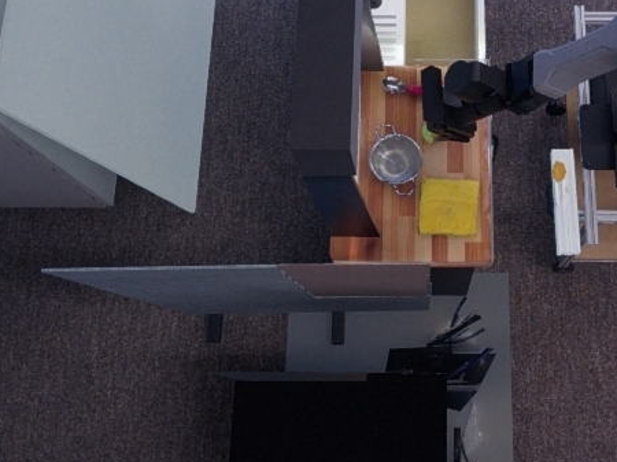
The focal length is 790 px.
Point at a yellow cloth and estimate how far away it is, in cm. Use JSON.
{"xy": [453, 217], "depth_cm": 141.9}
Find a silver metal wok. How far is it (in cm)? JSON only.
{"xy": [402, 152], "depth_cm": 146.3}
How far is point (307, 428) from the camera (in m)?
1.502
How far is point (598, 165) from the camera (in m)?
1.457
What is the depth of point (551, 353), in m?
1.869
